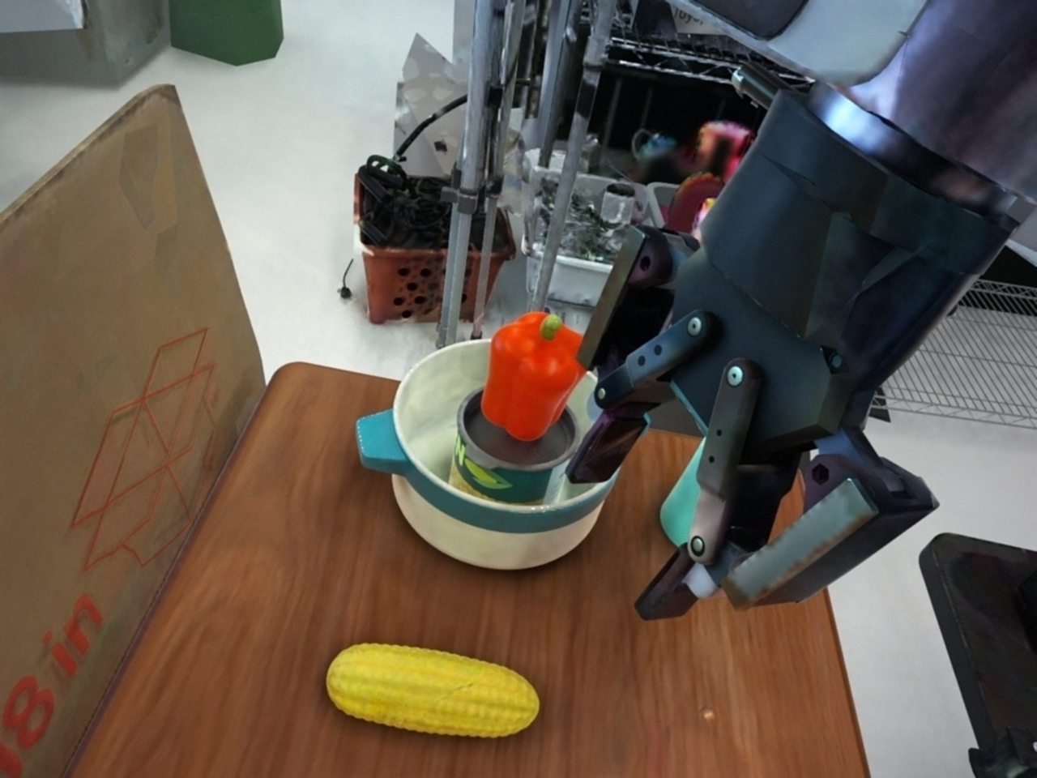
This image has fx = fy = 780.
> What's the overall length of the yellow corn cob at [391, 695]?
0.090 meters
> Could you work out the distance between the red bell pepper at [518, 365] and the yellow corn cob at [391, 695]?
0.152 meters
